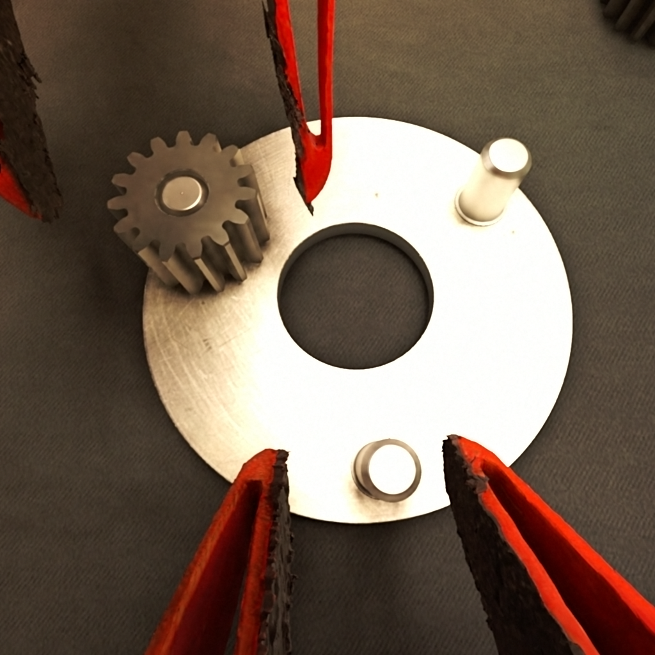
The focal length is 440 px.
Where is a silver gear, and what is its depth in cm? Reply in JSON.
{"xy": [179, 249], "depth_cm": 12.1}
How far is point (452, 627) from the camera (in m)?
0.122
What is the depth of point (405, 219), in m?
0.149
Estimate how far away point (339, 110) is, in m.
0.172
